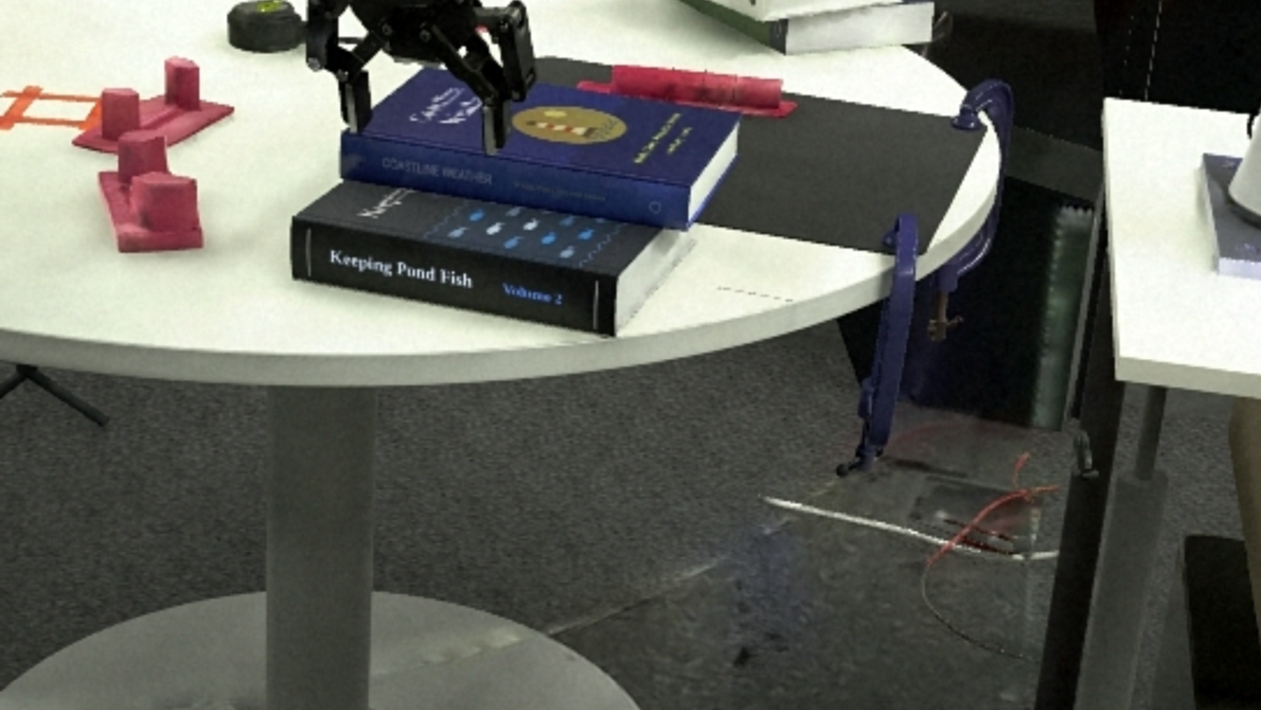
- closer one (the black tape measure, the pink bracket @ [158, 207]): The pink bracket.
- distance from camera to the dark book @ [423, 230]: 1.56 m.
- the dark book @ [423, 230] measured length: 0.26 m.
